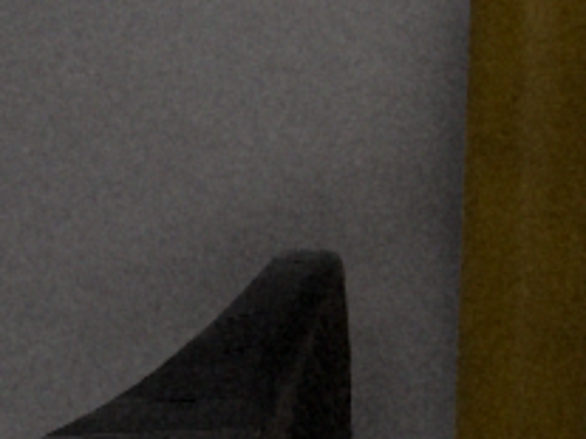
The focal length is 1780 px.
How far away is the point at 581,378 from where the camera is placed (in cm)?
18.1

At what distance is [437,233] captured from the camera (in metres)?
0.197

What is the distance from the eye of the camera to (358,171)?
0.651 feet

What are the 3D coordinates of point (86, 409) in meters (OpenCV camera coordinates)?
(-0.022, 0.021, 0.200)

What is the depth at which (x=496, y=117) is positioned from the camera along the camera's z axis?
0.600ft

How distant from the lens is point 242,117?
0.201 meters

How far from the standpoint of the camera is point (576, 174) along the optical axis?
18.1 centimetres

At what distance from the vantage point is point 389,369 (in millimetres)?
196

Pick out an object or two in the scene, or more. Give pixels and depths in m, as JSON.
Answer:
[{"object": "pin", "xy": [556, 72], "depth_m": 0.181}]

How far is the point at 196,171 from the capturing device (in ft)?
0.659
